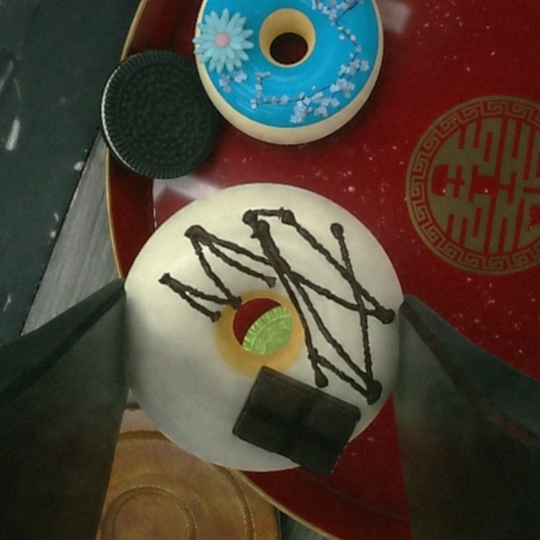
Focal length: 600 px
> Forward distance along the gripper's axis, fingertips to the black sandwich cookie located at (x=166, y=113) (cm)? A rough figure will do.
10 centimeters
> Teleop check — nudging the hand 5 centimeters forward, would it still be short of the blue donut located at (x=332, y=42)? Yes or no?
Yes
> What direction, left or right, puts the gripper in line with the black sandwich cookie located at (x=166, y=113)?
Left
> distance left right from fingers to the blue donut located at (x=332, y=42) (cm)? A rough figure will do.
2 centimeters to the right
